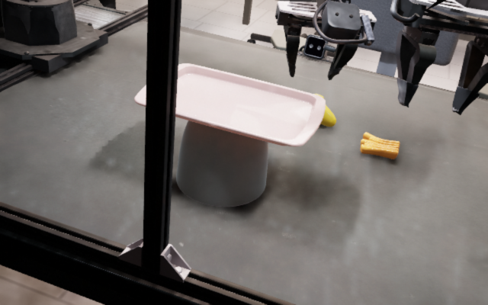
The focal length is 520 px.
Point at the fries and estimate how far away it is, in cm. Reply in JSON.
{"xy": [385, 148], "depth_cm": 82.6}
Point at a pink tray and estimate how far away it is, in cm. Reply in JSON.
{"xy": [240, 101], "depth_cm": 68.1}
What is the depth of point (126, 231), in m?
0.611
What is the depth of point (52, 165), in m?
0.704
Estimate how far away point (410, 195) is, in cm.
74.3
